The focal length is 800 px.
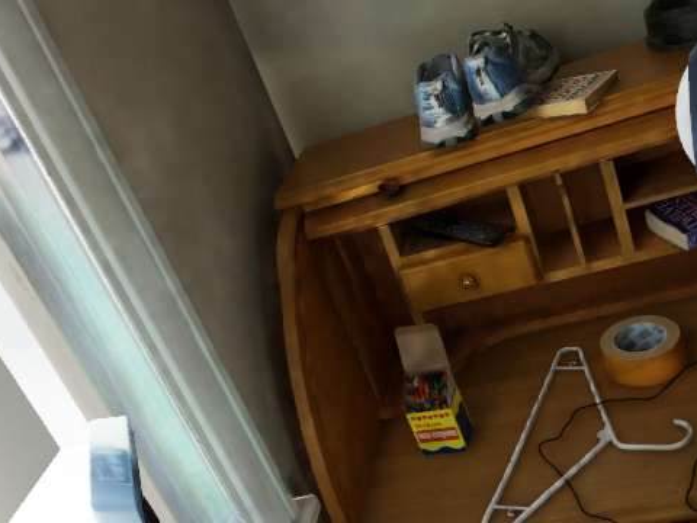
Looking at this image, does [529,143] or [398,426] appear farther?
[398,426]

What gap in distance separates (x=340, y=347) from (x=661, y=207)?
541 mm

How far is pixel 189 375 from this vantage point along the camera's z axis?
946mm

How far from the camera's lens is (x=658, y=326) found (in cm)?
123.8

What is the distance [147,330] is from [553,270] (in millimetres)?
662

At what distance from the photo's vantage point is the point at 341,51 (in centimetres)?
139.5

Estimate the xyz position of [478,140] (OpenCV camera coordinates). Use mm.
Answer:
(186, -173, 1151)

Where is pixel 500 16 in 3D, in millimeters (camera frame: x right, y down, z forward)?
(249, -402, 1323)

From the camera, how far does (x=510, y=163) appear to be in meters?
1.15

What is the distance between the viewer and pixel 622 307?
1.39 m

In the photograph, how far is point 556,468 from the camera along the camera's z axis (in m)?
1.12

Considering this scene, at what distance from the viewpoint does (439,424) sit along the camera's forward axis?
1.21 meters

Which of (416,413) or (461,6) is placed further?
(461,6)

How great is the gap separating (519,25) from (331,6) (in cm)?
31.4

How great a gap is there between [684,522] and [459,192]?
0.52 metres

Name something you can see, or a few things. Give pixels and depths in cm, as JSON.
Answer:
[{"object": "rectangular block", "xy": [583, 92], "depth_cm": 109.8}, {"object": "sneaker", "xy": [445, 106], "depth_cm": 112.9}, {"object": "wooden desk", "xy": [667, 128], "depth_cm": 107.3}, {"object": "dark slab", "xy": [426, 227], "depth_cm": 132.5}, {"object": "small drawer", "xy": [472, 284], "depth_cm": 126.1}, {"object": "grey blue sneakers", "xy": [506, 82], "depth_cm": 108.8}]

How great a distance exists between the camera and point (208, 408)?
3.171 feet

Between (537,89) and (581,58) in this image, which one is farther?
(581,58)
